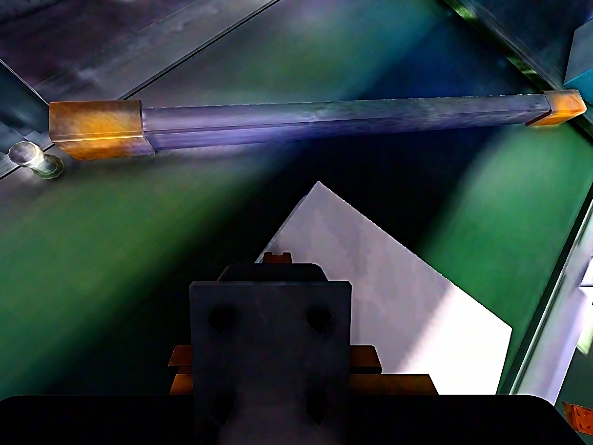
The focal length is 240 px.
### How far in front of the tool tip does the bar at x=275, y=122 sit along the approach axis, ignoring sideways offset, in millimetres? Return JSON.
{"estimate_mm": 97}

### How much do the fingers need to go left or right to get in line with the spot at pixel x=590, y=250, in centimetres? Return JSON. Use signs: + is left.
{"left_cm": -31.6}

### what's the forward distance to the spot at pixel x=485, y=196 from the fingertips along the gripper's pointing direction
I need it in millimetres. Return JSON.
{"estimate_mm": 119}

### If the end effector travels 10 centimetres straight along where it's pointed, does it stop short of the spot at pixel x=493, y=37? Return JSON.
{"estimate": true}

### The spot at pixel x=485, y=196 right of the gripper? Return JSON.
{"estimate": true}

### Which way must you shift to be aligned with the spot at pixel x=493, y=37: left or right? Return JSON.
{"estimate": "right"}

